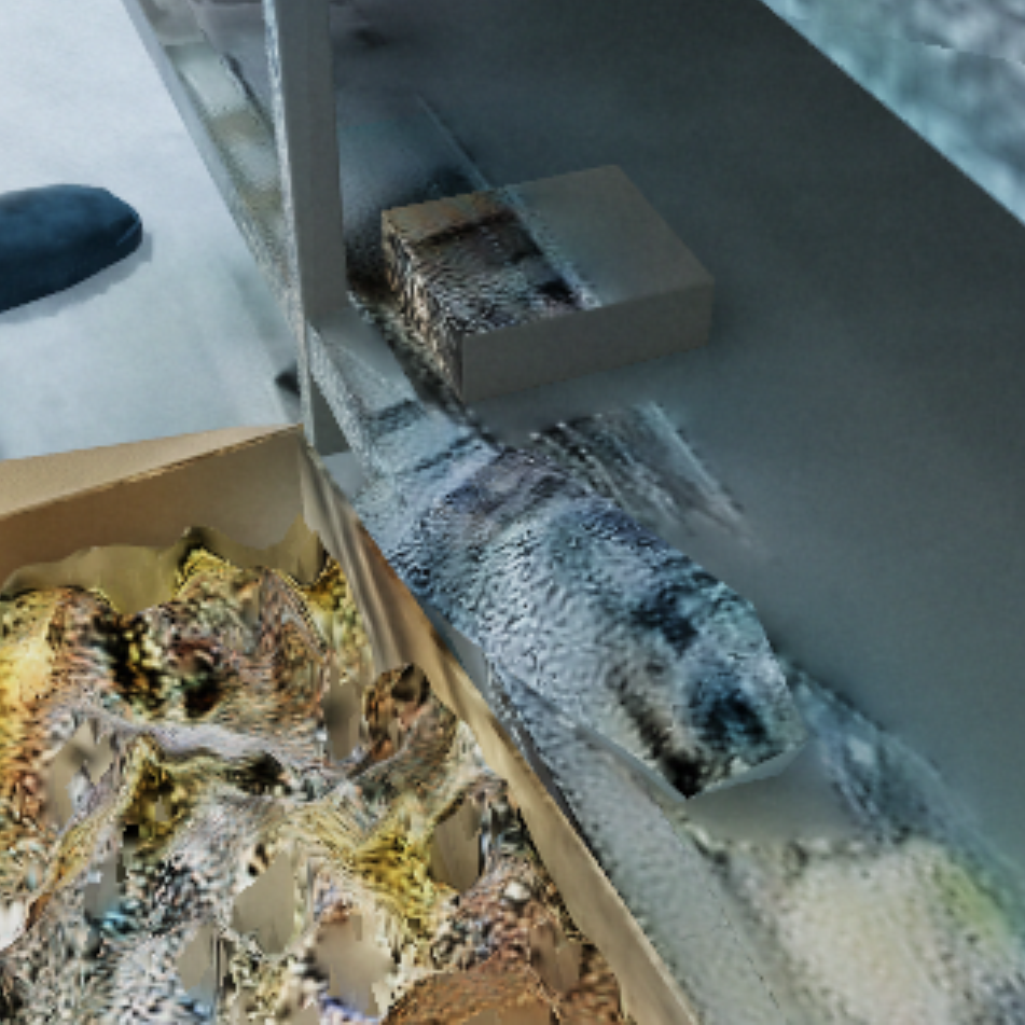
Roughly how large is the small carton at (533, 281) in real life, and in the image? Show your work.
Physical size ≈ 17.2 cm
Opposite edges: (407, 311), (686, 245)
Size in pixels = √((686 - 407)² + (311 - 245)²) = 287 px
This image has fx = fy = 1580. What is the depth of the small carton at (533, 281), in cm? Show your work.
Depth = focal length × physical size / size in pixels = 1580 × 17.2 / 287 = 94.7 cm
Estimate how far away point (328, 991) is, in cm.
61.8
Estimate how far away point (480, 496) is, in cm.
84.8
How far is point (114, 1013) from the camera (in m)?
0.63
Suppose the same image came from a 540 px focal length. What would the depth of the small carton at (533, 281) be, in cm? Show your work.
Depth = focal length × physical size / size in pixels = 540 × 17.2 / 287 = 32.4 cm
